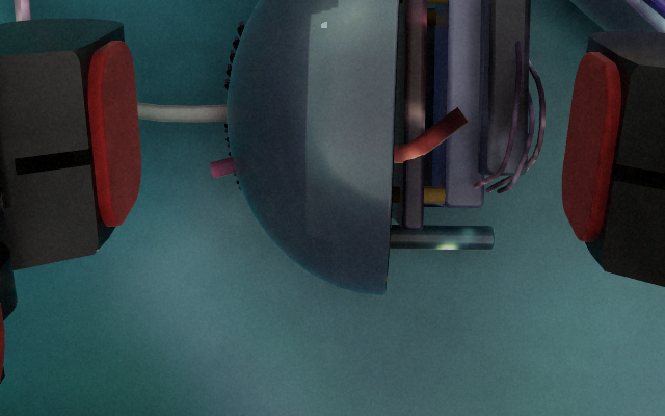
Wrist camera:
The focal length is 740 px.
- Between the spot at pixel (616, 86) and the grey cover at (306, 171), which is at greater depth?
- the grey cover at (306, 171)
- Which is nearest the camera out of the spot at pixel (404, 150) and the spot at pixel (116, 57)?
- the spot at pixel (116, 57)
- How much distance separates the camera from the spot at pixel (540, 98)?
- 6.5in
